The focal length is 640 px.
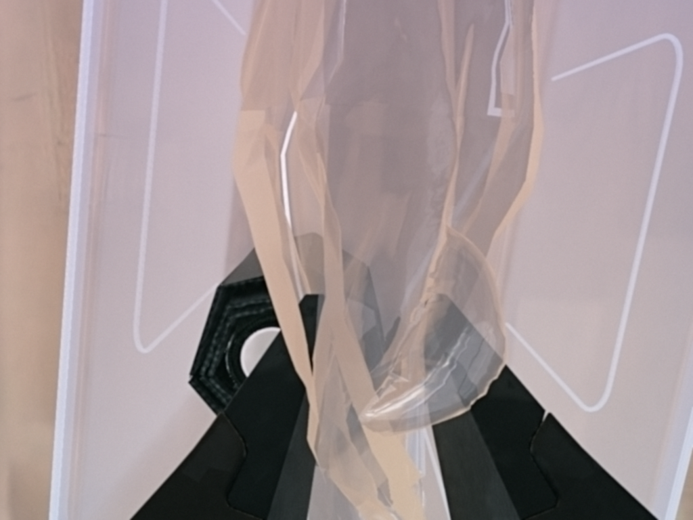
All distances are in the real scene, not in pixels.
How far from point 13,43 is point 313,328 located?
27.9 cm

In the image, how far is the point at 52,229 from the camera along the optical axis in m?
0.322

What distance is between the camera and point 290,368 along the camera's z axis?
0.308 feet

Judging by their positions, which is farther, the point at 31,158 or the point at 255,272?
the point at 31,158

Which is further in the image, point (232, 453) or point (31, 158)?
point (31, 158)

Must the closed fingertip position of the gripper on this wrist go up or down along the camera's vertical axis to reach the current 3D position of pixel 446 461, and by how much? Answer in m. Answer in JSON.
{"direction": "down", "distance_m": 0.022}

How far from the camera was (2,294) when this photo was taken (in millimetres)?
328

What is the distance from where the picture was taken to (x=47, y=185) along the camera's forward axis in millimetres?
318

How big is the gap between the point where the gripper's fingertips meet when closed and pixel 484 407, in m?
0.037

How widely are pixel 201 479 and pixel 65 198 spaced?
280mm

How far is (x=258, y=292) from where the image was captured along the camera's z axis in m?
0.237

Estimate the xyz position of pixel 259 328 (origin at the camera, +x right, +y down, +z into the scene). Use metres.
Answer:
(-0.030, 0.024, 0.222)

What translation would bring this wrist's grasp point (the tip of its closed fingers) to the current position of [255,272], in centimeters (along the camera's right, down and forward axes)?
(-3.8, -0.6, 11.5)

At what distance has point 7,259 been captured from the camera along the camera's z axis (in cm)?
32.5

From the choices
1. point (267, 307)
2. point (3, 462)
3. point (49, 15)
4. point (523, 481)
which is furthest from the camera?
point (3, 462)

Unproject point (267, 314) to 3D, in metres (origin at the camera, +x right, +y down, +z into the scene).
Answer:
(-0.027, 0.019, 0.222)

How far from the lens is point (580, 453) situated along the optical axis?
0.078 m

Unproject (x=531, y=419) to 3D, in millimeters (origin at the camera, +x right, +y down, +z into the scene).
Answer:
(24, 21, 84)

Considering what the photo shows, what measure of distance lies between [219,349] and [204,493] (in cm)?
15.6

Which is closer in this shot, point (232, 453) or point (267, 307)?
point (232, 453)

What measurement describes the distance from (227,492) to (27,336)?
11.78 inches

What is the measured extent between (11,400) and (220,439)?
1.009 ft

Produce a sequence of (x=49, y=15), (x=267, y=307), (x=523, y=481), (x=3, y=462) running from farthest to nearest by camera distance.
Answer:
(x=3, y=462) → (x=49, y=15) → (x=267, y=307) → (x=523, y=481)

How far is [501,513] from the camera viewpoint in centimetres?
7.6

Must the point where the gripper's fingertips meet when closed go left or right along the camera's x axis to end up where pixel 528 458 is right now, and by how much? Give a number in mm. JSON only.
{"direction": "right", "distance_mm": 17}

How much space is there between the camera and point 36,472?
1.131 ft

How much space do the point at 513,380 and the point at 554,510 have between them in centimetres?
2.3
